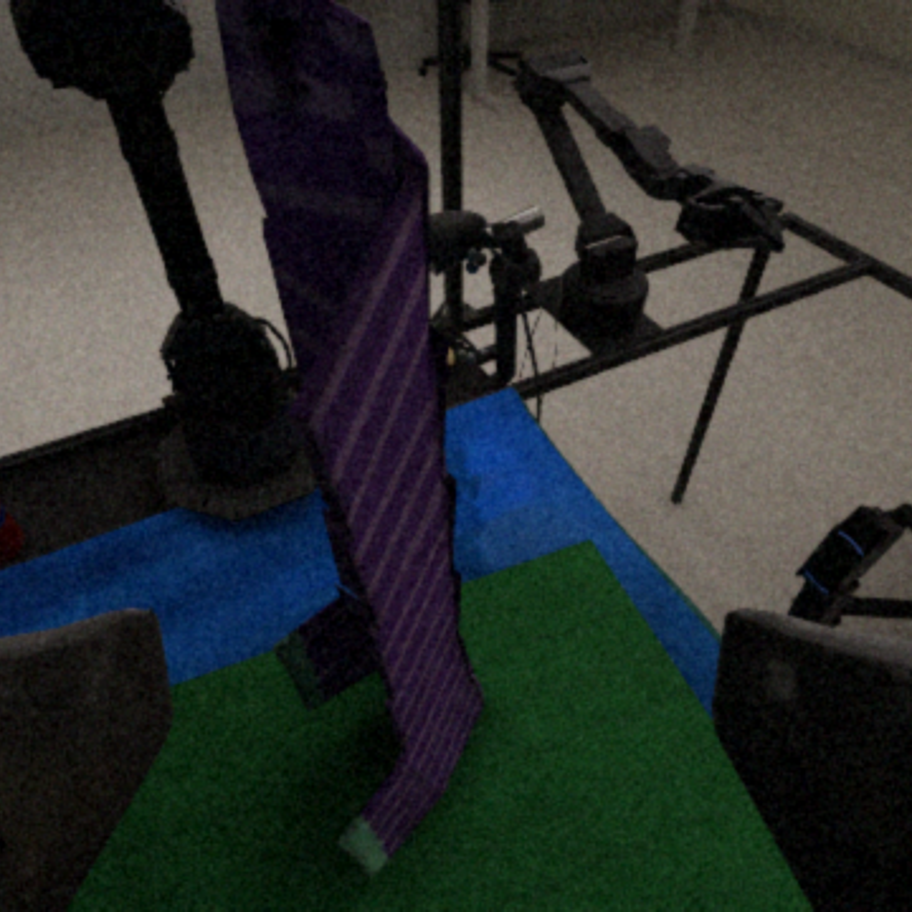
The lateral move that lines the hand up with the spot at pixel (358, 528) is 1.1 in left.
The approach depth from the fingertips to the spot at pixel (358, 528) is about 4.8 in.
The gap from the gripper tips to the spot at pixel (371, 591) is around 6.4 in.
